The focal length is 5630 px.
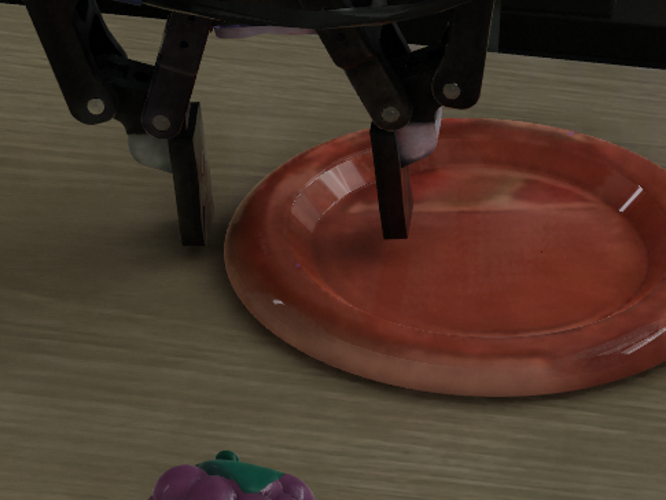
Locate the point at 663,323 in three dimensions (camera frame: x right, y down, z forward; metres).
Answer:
(0.094, 0.021, 1.591)

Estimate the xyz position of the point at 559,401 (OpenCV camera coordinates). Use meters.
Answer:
(0.063, 0.042, 1.573)

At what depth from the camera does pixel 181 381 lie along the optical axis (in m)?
1.575

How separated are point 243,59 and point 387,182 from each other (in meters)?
0.129

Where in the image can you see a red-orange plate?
(506, 304)

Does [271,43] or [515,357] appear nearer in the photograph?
[515,357]

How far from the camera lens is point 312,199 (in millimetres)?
1644

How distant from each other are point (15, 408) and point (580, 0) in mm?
1563

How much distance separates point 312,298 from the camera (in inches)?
62.71

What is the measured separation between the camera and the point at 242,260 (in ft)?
5.296

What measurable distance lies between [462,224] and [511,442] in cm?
10.7

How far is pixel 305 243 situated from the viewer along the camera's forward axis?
1.628 m

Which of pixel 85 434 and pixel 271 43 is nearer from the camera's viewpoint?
pixel 85 434

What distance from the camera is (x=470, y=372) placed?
5.152 feet

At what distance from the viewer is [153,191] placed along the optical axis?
1.658m

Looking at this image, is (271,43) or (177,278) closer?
(177,278)

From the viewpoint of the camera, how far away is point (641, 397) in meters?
1.576

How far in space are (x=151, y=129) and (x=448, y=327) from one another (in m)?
0.102
